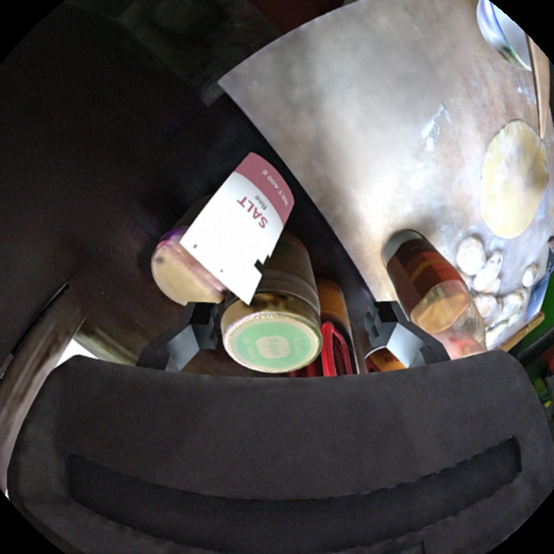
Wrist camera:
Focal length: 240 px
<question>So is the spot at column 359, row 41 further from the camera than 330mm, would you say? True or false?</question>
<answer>False.</answer>
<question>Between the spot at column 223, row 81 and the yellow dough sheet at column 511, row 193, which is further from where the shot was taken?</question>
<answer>The yellow dough sheet at column 511, row 193.</answer>
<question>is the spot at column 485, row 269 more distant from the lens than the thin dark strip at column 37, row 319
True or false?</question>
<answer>True.</answer>
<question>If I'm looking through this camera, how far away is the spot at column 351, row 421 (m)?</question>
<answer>0.056m.</answer>
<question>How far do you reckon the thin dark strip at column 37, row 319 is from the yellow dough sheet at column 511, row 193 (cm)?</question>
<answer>54.4cm.</answer>
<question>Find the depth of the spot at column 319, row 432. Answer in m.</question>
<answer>0.054m.</answer>
